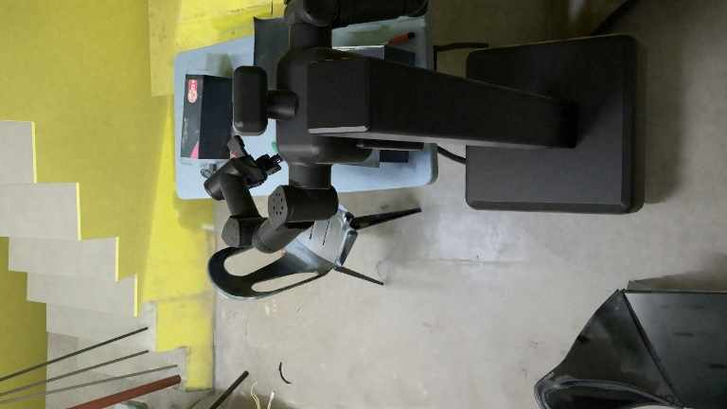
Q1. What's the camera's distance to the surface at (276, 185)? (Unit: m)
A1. Somewhere near 2.51 m.

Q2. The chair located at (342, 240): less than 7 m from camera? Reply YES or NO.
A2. YES

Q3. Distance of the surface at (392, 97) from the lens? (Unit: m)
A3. Depth: 1.42 m.

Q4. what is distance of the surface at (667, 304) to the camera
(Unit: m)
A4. Looks like 2.01 m.

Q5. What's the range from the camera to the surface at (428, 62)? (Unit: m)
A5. That's 2.14 m.

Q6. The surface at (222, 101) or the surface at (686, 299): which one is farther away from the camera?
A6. The surface at (222, 101) is further.

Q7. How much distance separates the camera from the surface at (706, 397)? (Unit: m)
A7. It's roughly 1.96 m from the lens.

